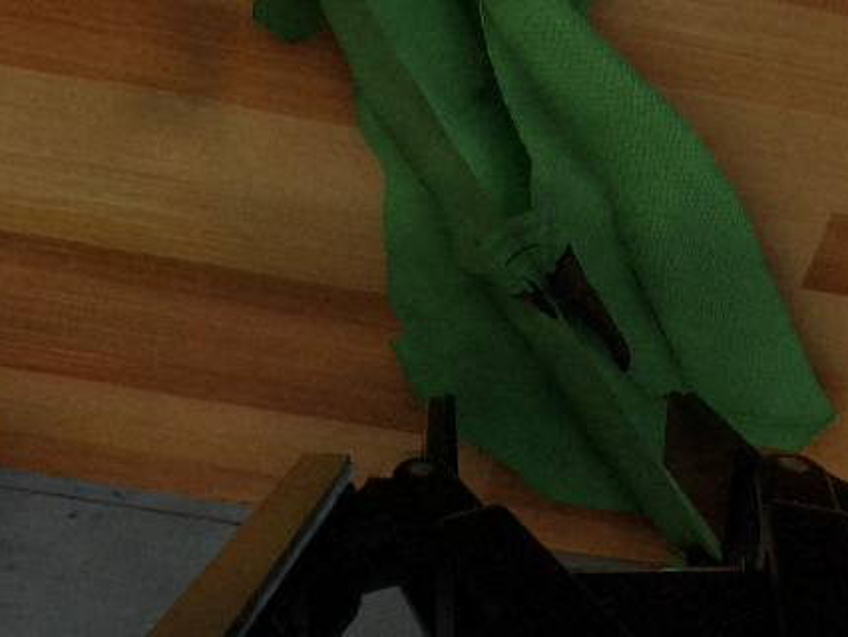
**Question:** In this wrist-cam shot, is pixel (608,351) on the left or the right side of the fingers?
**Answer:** Measured against the claw, pixel (608,351) lies right.

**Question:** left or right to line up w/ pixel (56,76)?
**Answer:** The lateral correction needed for pixel (56,76) is to the left.

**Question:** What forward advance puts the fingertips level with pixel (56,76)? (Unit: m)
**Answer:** The forward distance from the fingertips along the tool axis to pixel (56,76) is 0.066m.

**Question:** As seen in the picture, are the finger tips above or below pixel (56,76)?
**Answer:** The finger tips appear below pixel (56,76) in the picture.

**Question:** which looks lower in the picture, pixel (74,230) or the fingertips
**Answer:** In the picture, the fingertips appear lower than pixel (74,230).

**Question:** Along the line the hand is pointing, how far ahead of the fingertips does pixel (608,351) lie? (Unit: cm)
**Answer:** The remaining forward travel before the fingers are even with pixel (608,351) is 3.2cm.

